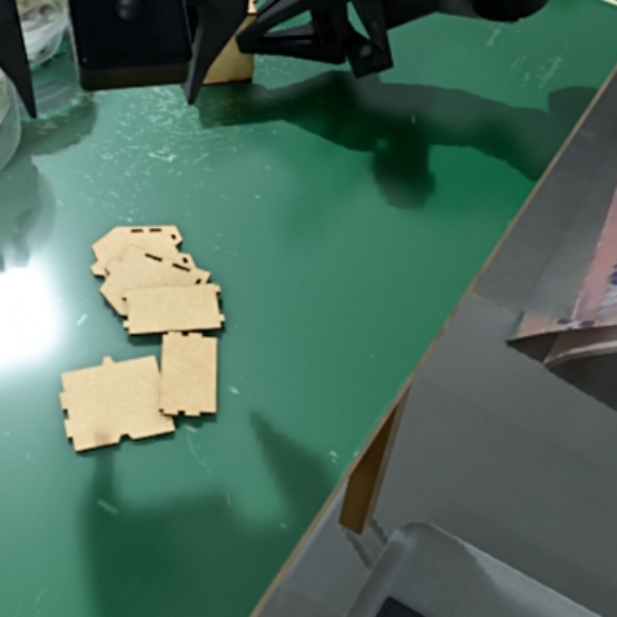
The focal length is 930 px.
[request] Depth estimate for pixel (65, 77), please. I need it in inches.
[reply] 27.6 inches
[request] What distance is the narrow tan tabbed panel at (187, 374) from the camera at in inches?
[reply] 20.7 inches
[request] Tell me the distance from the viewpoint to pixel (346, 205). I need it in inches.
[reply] 25.0 inches
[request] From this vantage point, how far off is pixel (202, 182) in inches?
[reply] 25.1 inches
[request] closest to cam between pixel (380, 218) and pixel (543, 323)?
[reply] Pixel (380, 218)
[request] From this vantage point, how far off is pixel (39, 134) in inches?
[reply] 25.8 inches
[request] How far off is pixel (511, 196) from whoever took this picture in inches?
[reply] 25.9 inches
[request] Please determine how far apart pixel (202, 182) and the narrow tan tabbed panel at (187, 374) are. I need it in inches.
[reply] 6.6 inches
